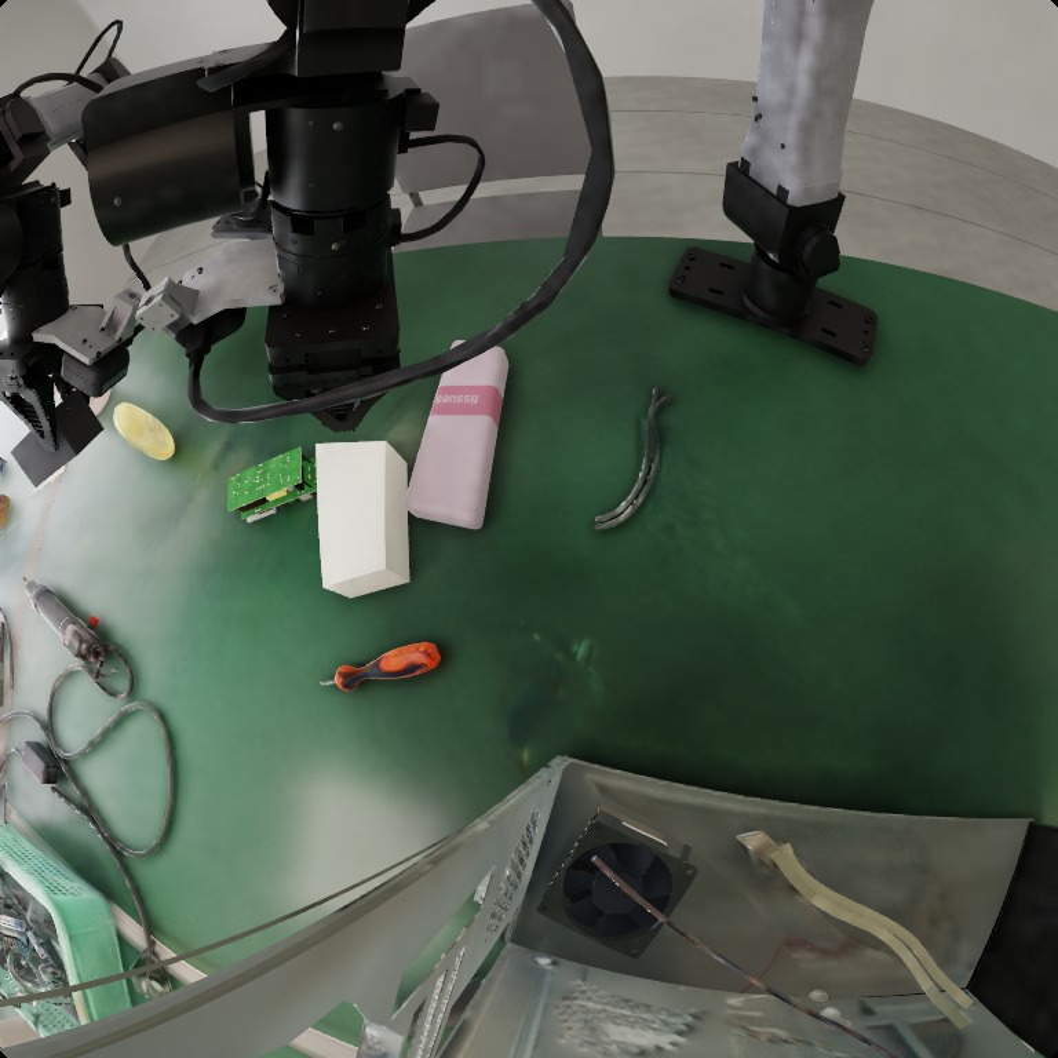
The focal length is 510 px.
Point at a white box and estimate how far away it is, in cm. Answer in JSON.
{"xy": [347, 561], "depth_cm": 36.0}
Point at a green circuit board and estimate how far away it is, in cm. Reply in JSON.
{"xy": [276, 474], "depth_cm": 41.3}
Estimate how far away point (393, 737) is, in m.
0.35
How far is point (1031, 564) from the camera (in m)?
0.29
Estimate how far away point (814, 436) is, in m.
0.37
